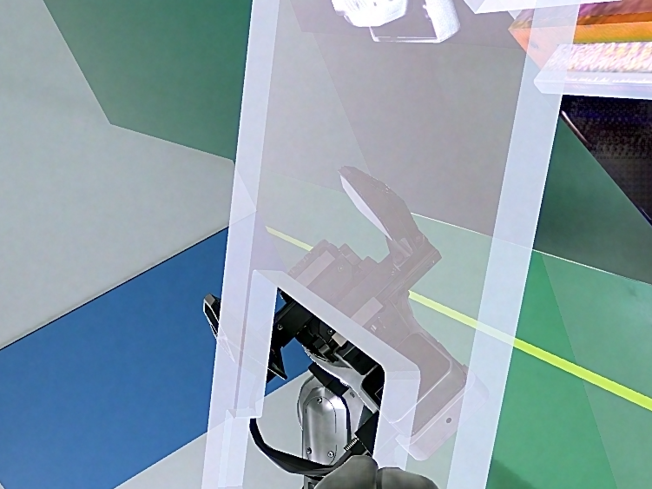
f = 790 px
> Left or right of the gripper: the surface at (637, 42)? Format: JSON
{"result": "right"}
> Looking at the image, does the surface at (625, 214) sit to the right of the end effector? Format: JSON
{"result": true}
